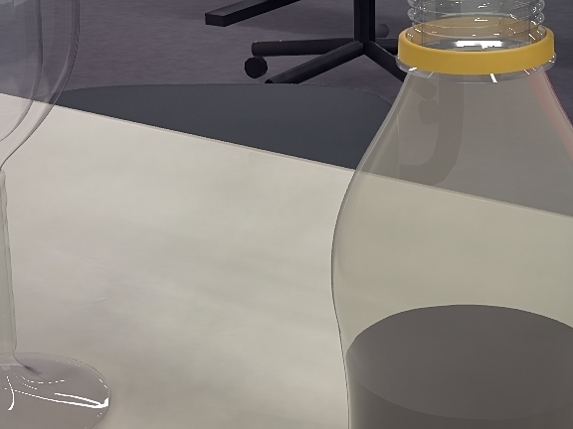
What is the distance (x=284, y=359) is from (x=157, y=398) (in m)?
0.047

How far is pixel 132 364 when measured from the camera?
46.2 centimetres

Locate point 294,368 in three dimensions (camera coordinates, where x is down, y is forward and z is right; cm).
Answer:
(5.0, 45.6, 0.3)

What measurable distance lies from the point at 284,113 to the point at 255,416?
4.050 ft

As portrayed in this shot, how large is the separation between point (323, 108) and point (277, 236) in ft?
3.635

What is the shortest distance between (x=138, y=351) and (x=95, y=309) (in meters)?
0.039

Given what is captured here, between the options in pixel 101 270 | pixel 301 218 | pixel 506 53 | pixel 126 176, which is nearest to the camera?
pixel 506 53

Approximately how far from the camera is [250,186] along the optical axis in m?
0.620

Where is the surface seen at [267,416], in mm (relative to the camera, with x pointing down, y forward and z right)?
(61, 427, -6)

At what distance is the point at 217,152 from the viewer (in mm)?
666

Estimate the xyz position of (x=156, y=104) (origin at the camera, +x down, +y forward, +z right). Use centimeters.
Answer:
(-13.3, 169.9, -15.7)

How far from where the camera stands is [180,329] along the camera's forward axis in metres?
0.486

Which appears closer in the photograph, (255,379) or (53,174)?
(255,379)

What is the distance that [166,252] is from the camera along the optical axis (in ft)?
1.808

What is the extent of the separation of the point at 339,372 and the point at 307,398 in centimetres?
2.0

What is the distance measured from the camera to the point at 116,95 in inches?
68.52

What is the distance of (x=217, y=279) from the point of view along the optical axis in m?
0.525

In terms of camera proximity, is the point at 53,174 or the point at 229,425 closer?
the point at 229,425

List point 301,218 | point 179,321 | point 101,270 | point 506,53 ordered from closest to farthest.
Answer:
point 506,53
point 179,321
point 101,270
point 301,218

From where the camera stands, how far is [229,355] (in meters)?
0.467

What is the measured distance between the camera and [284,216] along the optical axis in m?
0.584

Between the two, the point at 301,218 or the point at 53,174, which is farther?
the point at 53,174

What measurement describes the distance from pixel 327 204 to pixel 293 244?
0.047 metres
